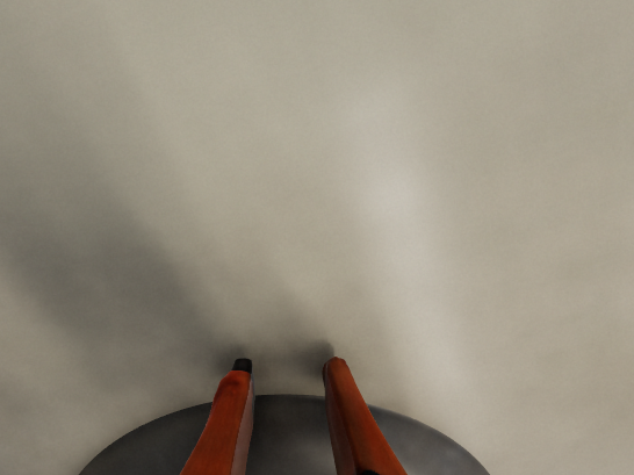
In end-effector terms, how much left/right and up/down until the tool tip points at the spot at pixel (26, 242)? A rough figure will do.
Left: 9 centimeters / up: 5 centimeters
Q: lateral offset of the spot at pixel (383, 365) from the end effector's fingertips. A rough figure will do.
Right: 4 centimeters
